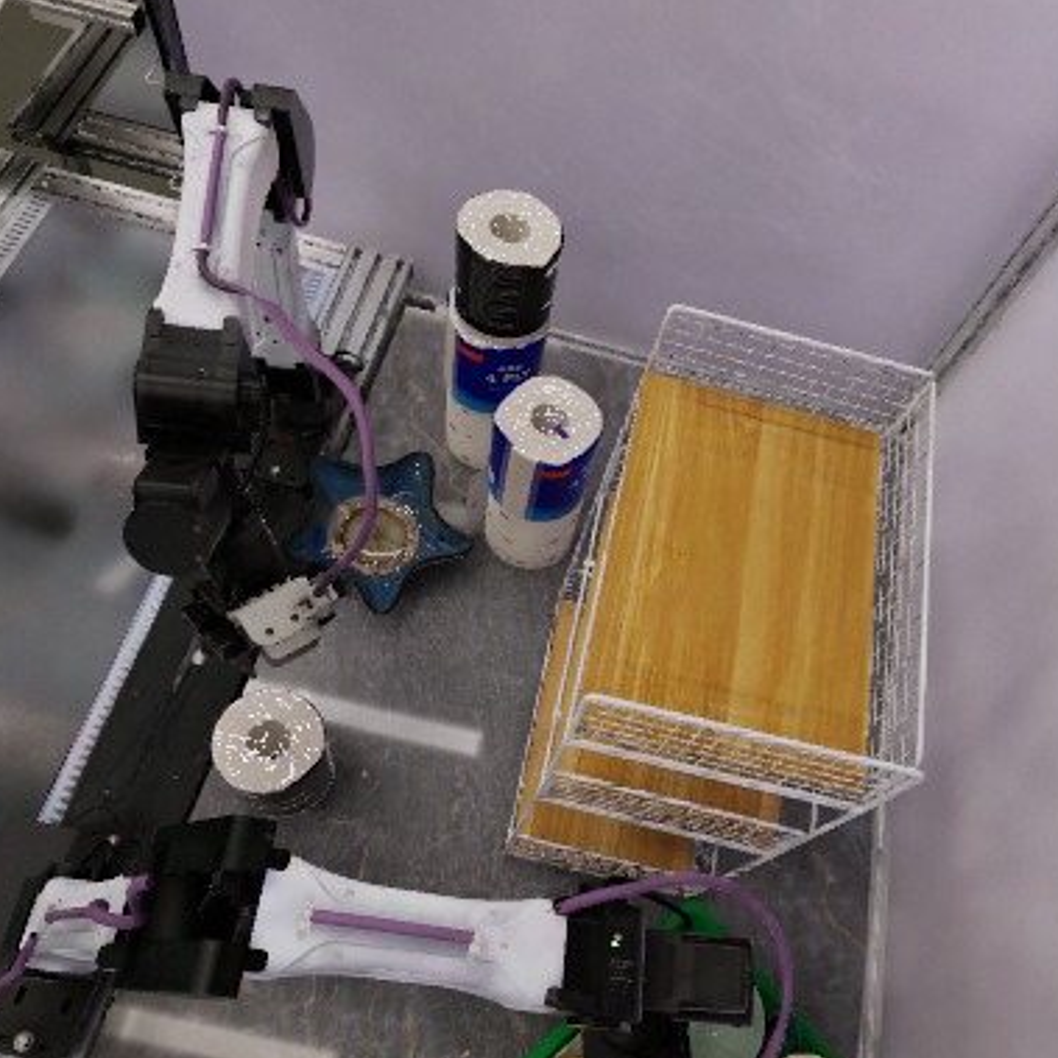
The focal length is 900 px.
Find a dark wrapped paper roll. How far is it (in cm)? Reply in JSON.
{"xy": [501, 255], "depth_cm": 83.0}
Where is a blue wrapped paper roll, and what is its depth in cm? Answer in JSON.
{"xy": [548, 436], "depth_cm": 88.3}
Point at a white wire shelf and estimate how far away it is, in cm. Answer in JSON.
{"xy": [771, 850], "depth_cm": 70.2}
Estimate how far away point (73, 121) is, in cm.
127.8
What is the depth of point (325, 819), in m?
0.912
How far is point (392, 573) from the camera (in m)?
1.029
